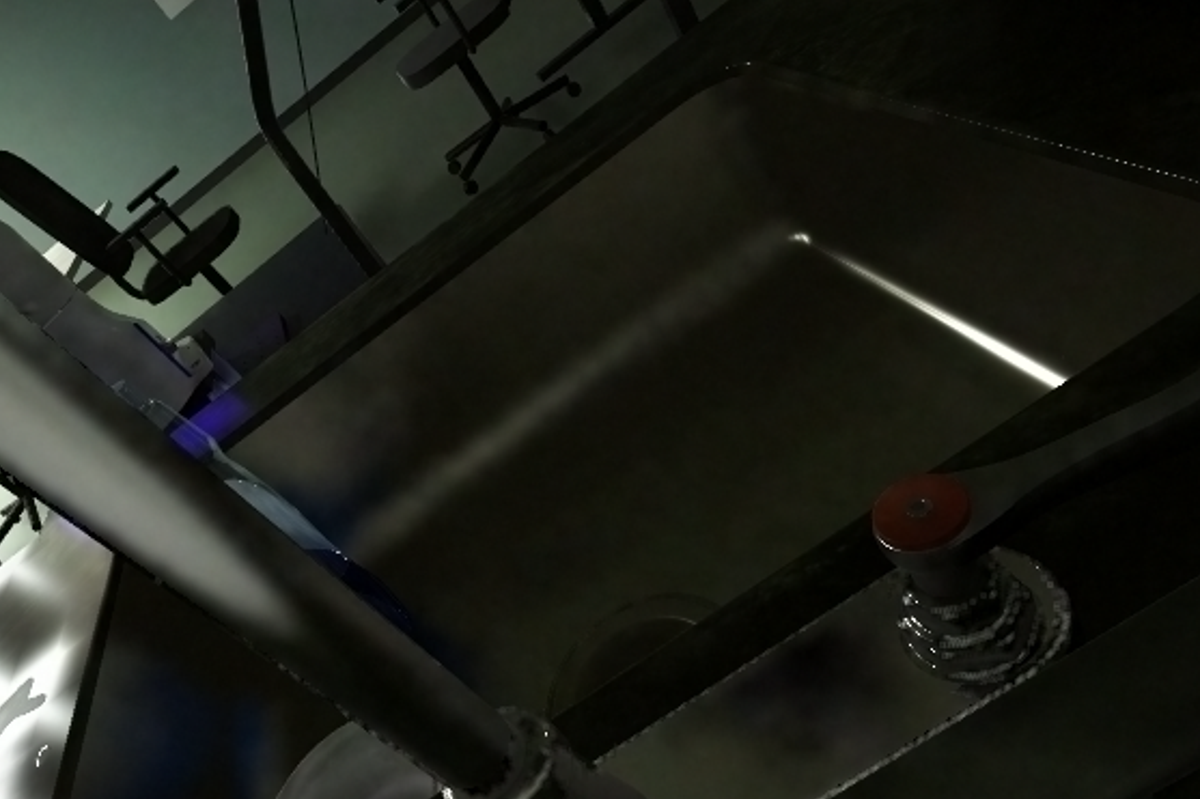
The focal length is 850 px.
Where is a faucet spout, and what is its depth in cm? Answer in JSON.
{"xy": [298, 604], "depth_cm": 13.7}
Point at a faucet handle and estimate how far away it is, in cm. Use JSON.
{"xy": [938, 550], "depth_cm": 16.4}
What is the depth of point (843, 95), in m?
0.442
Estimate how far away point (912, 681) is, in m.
0.193
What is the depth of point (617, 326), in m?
0.635
